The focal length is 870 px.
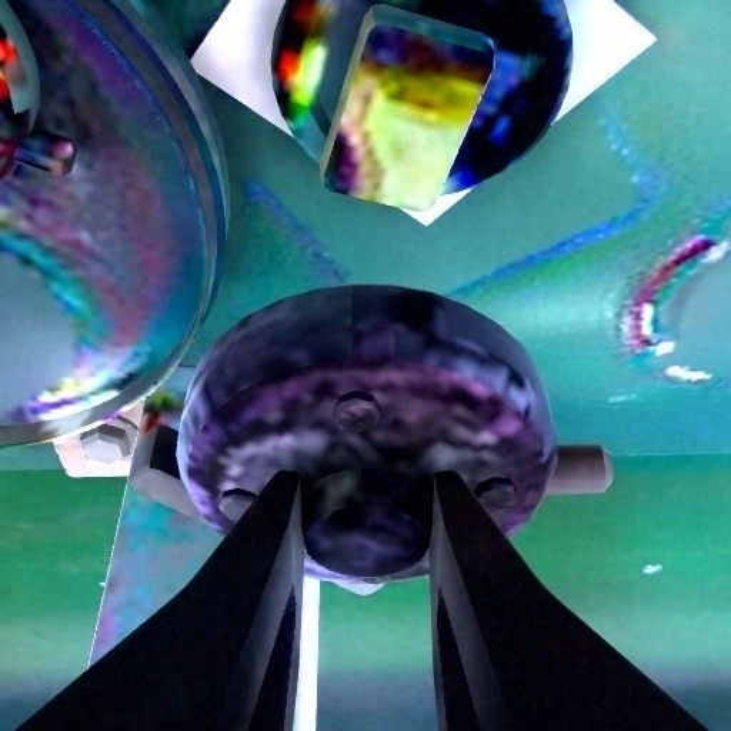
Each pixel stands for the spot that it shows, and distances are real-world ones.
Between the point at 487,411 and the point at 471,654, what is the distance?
1.36 inches

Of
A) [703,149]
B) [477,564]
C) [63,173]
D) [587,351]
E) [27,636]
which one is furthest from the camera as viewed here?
[27,636]

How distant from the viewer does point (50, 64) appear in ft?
0.50

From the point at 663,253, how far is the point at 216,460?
5.31 inches

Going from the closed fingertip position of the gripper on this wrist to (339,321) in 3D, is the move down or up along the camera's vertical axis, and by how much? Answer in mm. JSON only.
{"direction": "up", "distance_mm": 24}

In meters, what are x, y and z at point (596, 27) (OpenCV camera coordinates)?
(0.043, -0.063, 0.163)

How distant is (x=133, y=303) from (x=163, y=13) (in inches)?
2.43

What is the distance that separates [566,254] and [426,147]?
0.06 metres

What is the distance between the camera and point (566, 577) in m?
0.32

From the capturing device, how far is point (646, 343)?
22.8 cm

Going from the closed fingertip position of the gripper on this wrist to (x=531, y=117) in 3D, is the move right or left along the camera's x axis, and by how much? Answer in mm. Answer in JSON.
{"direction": "right", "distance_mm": 32}

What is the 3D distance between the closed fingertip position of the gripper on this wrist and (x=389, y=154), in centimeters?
7.6

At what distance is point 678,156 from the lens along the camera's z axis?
0.612 feet

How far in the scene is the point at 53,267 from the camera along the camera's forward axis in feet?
0.61

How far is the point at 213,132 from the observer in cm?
17.4

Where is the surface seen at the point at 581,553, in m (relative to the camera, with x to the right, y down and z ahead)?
(0.076, 0.066, 0.306)

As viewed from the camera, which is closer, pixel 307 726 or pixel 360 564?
pixel 360 564

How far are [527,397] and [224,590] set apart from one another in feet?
0.15

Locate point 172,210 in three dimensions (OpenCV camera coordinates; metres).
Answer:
(-0.039, -0.031, 0.175)

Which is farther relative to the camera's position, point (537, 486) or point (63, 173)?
point (63, 173)

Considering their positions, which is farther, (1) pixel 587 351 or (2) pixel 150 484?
(1) pixel 587 351

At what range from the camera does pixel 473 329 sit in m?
0.11

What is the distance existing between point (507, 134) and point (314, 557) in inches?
3.80

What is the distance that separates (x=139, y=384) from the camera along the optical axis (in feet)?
0.69

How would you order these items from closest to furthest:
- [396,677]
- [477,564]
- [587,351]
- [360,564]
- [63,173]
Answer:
[477,564] < [360,564] < [63,173] < [587,351] < [396,677]

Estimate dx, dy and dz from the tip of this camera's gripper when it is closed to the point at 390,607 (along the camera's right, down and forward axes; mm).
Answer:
(9, 73, 215)

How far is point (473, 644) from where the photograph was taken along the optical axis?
78mm
